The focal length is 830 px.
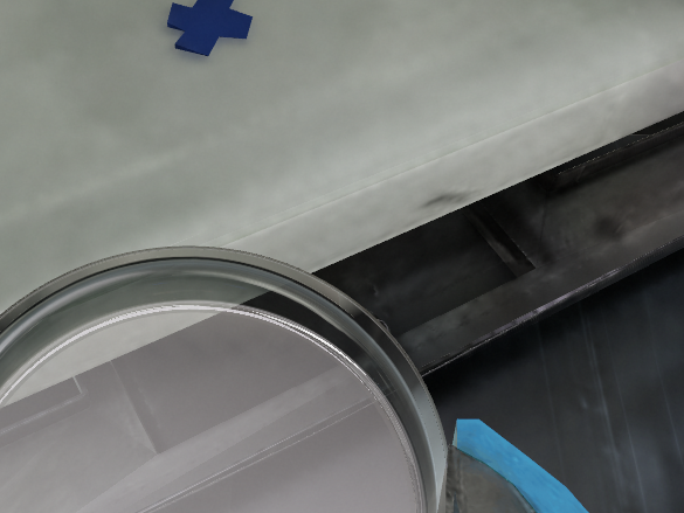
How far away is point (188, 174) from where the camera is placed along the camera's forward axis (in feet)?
0.720

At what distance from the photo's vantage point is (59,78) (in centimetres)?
23.5

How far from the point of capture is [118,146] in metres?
0.222

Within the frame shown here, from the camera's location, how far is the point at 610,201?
30.5cm

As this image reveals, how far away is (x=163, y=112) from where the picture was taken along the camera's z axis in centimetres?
23.1

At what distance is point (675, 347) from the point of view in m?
0.292

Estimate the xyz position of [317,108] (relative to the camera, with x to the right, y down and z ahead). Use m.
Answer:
(-0.008, -0.042, 0.239)

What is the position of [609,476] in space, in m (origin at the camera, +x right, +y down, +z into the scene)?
(0.082, 0.069, 0.262)

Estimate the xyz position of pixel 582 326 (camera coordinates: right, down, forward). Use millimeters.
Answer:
(82, 25, 295)

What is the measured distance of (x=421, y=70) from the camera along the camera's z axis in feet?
0.830

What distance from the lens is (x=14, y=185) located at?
0.210m

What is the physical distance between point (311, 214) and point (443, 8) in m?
0.089

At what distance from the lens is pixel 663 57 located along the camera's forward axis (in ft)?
0.883

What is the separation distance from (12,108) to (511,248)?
16.7 centimetres

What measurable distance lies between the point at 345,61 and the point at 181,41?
4.9cm
